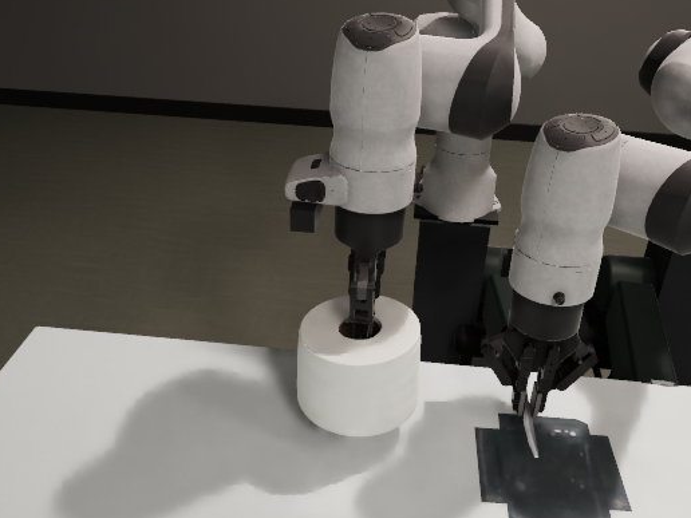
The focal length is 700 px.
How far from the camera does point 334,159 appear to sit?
2.267ft

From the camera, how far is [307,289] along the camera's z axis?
7.766 feet

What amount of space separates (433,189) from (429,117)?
27.60 inches

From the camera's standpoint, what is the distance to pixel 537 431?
834 millimetres

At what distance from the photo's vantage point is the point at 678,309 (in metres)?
1.453

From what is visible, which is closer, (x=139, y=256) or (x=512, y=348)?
(x=512, y=348)

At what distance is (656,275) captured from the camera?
4.801 feet

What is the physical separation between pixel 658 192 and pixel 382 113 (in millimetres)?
278

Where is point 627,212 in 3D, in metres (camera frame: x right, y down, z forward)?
(0.282, -0.047, 0.700)

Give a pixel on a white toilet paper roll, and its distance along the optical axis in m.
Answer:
[366, 374], 0.725 m

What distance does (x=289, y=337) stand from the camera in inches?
84.52

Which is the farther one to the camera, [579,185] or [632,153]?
[632,153]

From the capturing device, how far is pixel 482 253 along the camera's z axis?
1439mm

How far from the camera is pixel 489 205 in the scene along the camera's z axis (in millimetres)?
1429

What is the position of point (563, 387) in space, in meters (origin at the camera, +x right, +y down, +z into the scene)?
(0.245, 0.145, 0.791)

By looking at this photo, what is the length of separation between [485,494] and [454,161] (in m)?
0.751

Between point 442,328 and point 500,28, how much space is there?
3.008ft

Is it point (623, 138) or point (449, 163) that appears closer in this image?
point (623, 138)
